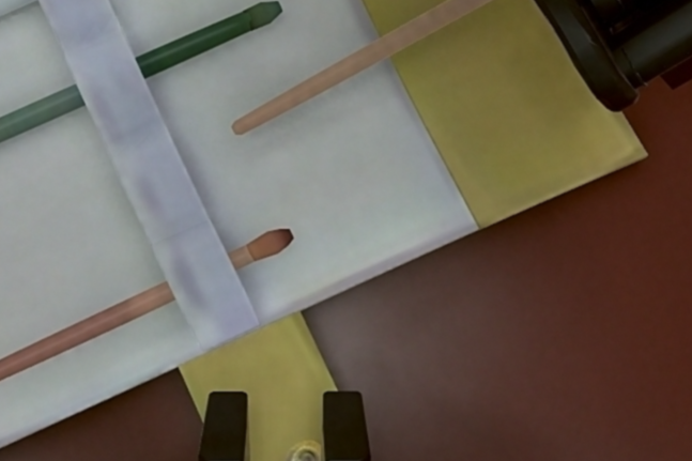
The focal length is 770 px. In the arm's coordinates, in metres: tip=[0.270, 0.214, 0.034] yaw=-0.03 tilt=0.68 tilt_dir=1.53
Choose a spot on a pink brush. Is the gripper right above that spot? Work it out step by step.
Pink brush: at (142, 298)
Spot straight below the gripper: (285, 420)
Offset right in the picture ≈ -0.033 m
Offset up in the picture ≈ 0.027 m
Picture right, in the arm's axes = (cos(yaw), sin(yaw)) = (cos(-0.03), sin(-0.03)) = (1.000, -0.030)
Picture up, in the arm's axes = (-sin(yaw), cos(yaw)) = (0.030, 1.000)
Move = offset right * picture right + offset up * picture up = -0.033 * (1.000, -0.030) + 0.027 * (0.030, 1.000) = (-0.032, 0.028) m
Target = tip + move = (0.270, 0.214) + (-0.032, 0.028) = (0.238, 0.242) m
Length of the move = sqrt((-0.032)^2 + 0.028^2) = 0.043 m
Lined up (within 0.02 m)? 0.043 >= 0.02, so no
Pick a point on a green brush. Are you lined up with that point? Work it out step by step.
Green brush: at (11, 127)
Spot straight below the gripper: (285, 420)
Offset right in the picture ≈ -0.065 m
Offset up in the picture ≈ 0.068 m
Picture right, in the arm's axes = (cos(yaw), sin(yaw)) = (cos(-0.03), sin(-0.03)) = (1.000, -0.030)
Picture up, in the arm's axes = (-sin(yaw), cos(yaw)) = (0.030, 1.000)
Move = offset right * picture right + offset up * picture up = -0.065 * (1.000, -0.030) + 0.068 * (0.030, 1.000) = (-0.063, 0.070) m
Target = tip + move = (0.270, 0.214) + (-0.063, 0.070) = (0.207, 0.284) m
Length of the move = sqrt((-0.063)^2 + 0.070^2) = 0.094 m
Lined up (within 0.02 m)? 0.094 >= 0.02, so no
